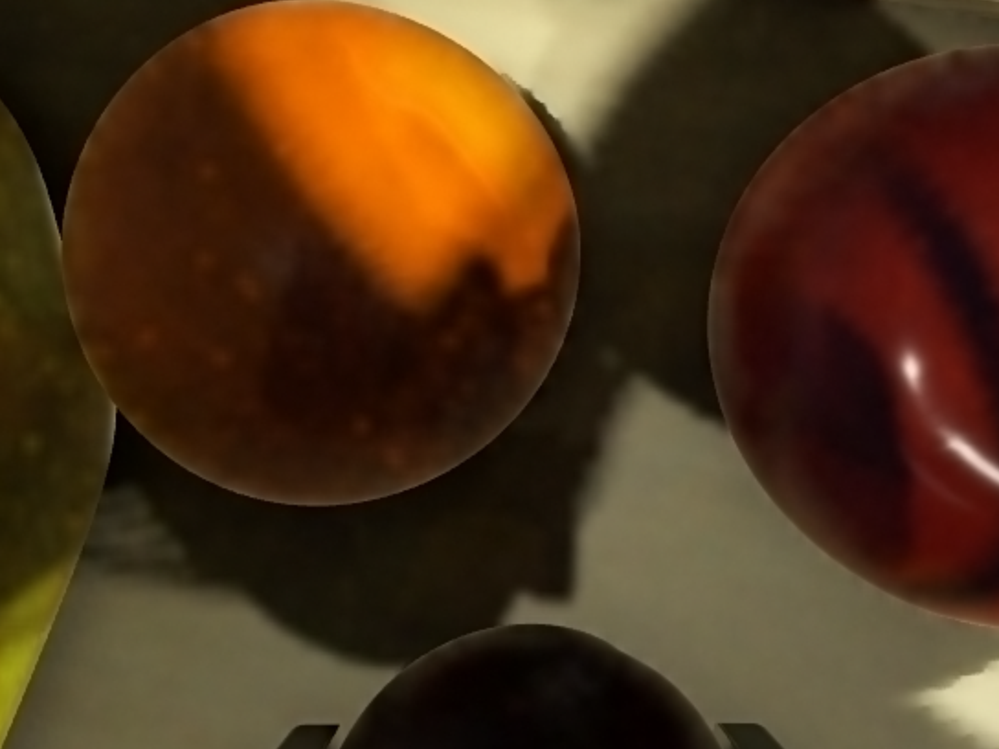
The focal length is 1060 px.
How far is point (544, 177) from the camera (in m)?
0.138
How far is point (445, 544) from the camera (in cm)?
19.1
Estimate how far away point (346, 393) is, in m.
0.127
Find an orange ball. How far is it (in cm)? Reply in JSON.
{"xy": [300, 261], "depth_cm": 12.0}
